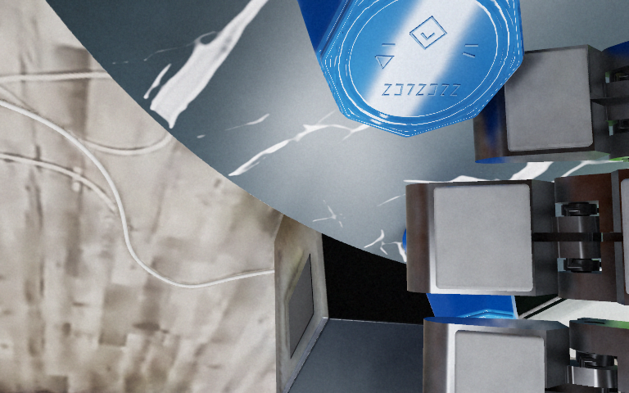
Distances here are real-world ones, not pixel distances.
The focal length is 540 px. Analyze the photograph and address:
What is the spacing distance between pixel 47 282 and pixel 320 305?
1.10m

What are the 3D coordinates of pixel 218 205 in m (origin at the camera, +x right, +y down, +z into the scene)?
(-0.259, 0.025, 1.460)

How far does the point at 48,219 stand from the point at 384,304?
38.11 inches

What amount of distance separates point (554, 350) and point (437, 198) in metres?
0.04

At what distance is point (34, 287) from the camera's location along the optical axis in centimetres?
171.9

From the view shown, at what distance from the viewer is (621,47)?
14.8cm

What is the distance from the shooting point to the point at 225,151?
12.50 inches

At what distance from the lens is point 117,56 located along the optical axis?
264 mm

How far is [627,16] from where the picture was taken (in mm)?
263

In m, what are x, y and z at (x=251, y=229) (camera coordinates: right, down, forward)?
(-0.181, 0.095, 1.548)

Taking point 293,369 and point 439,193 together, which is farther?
point 293,369

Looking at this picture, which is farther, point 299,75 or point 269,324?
point 269,324

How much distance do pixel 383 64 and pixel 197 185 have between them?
51.39 inches

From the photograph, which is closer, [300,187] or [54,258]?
[300,187]

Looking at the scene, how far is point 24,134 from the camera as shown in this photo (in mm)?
1232

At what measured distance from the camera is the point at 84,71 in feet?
3.65

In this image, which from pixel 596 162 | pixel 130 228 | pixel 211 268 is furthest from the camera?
pixel 211 268

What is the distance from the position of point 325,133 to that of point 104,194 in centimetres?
122.0

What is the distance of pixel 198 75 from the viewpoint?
0.904 ft

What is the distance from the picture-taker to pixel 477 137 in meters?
0.15

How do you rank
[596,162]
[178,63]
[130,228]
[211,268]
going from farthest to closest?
1. [211,268]
2. [130,228]
3. [596,162]
4. [178,63]

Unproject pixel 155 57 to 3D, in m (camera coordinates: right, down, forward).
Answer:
(-0.078, -0.068, 0.266)

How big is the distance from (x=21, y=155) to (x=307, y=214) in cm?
114.6
